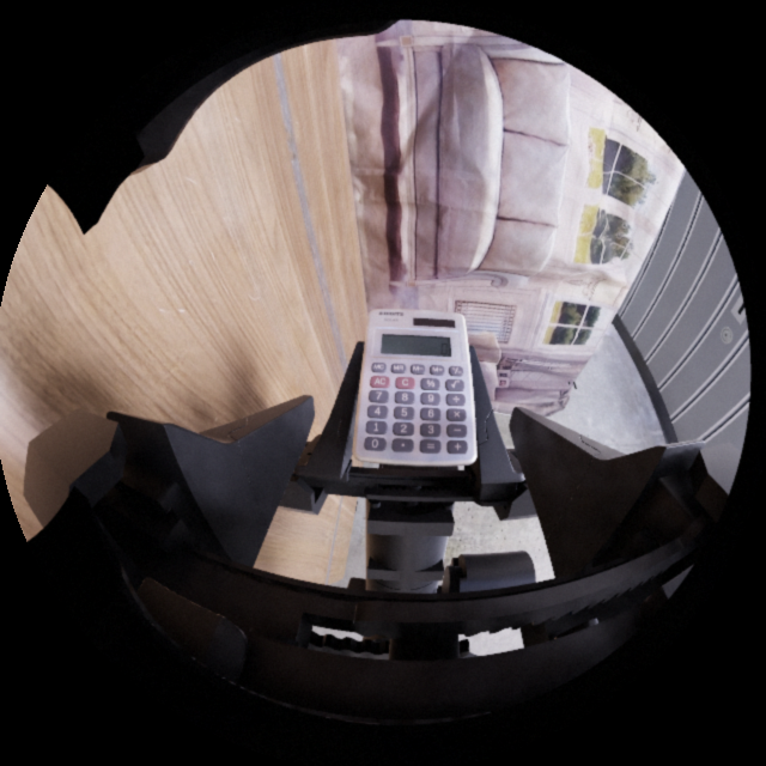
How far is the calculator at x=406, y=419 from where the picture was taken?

0.122 m from the camera.

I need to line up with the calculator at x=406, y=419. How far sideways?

Roughly 0.003 m to the left for the calculator at x=406, y=419.

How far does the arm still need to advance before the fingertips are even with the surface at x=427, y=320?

0.053 m or so.

